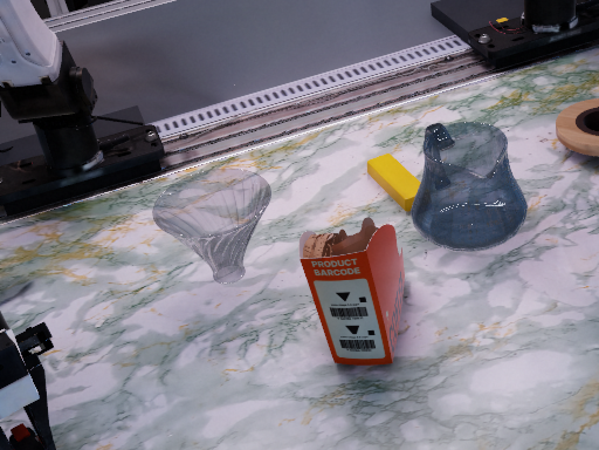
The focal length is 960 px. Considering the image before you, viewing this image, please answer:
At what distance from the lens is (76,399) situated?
814 millimetres

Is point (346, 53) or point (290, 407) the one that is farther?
point (346, 53)

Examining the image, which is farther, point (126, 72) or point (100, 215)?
point (126, 72)

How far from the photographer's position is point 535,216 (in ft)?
3.042

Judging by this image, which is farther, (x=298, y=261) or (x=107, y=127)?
(x=107, y=127)

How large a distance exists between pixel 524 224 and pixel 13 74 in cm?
52.8

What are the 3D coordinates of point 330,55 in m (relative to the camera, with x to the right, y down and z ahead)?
(0.042, -0.227, 1.282)

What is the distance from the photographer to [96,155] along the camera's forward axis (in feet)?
3.545

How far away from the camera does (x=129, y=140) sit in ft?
3.587

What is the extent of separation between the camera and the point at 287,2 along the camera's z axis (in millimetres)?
1455

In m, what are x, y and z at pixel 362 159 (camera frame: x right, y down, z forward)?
(0.069, -0.072, 1.059)

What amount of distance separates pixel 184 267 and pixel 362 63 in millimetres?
440

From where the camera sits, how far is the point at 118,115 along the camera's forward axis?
1.182m

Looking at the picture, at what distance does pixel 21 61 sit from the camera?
37.28 inches

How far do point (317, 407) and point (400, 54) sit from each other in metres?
0.624

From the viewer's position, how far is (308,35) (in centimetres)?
134.5

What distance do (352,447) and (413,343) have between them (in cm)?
12.0
